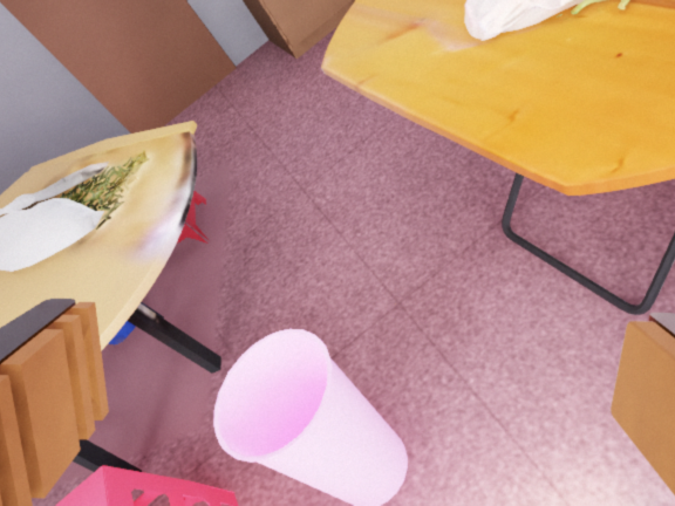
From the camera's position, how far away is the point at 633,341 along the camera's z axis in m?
0.067

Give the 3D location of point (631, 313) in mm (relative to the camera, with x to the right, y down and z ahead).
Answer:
(734, 151, 1327)

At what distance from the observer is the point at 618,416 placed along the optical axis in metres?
0.071

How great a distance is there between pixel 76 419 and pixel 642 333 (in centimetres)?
7.0

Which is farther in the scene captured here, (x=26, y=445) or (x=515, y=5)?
(x=515, y=5)

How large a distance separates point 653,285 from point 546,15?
699 mm

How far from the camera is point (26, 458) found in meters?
0.057

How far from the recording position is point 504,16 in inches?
39.61

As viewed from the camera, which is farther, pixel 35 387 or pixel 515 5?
pixel 515 5

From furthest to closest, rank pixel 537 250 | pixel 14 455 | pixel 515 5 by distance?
1. pixel 537 250
2. pixel 515 5
3. pixel 14 455

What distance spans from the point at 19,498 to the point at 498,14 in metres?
1.119

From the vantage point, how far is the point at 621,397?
70mm

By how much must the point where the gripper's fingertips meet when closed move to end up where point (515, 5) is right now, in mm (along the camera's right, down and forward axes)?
(325, -472, 915)

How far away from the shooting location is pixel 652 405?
6.3cm

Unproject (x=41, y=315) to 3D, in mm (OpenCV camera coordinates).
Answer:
(-35, 8, 66)

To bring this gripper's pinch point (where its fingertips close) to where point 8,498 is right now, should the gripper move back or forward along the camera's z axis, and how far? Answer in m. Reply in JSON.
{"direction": "back", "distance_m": 0.018}

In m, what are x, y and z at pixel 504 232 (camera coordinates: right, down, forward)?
(0.527, -0.065, 1.685)

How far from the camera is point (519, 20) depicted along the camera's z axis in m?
0.996

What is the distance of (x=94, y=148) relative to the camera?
72.69 inches

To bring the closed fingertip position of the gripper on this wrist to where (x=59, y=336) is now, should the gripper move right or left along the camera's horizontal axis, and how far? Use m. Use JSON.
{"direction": "left", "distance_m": 0.034}

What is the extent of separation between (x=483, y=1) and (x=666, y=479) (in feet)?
3.788

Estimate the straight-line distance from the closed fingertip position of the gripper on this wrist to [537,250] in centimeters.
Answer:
161.6

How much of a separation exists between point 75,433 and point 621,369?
0.226 ft

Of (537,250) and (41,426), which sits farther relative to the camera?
(537,250)

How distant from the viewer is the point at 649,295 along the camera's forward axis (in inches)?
50.33

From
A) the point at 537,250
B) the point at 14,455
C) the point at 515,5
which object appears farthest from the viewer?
the point at 537,250
